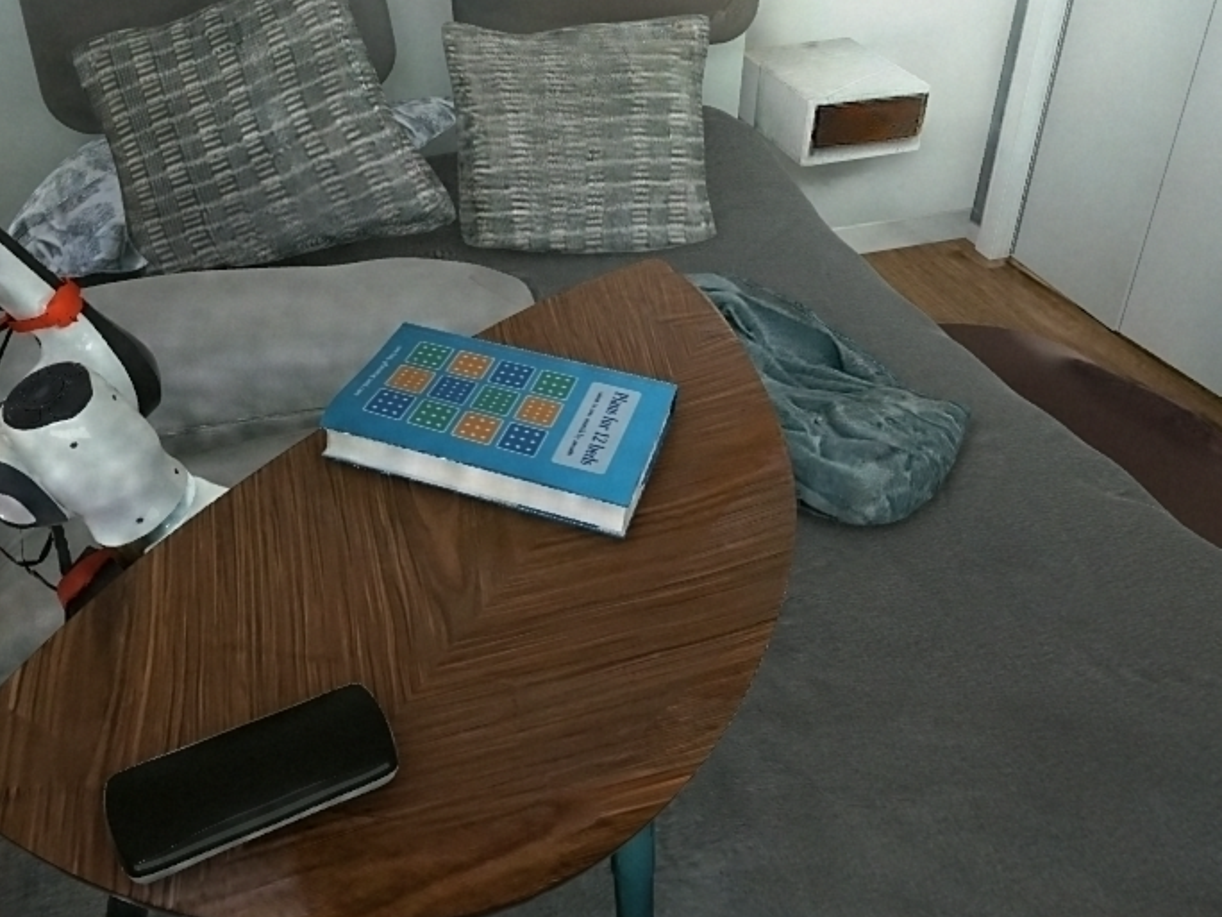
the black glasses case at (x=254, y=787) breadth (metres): 0.06
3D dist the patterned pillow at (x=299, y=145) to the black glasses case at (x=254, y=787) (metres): 1.46
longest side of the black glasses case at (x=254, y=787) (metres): 0.15
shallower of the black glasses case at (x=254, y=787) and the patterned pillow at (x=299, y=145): black glasses case
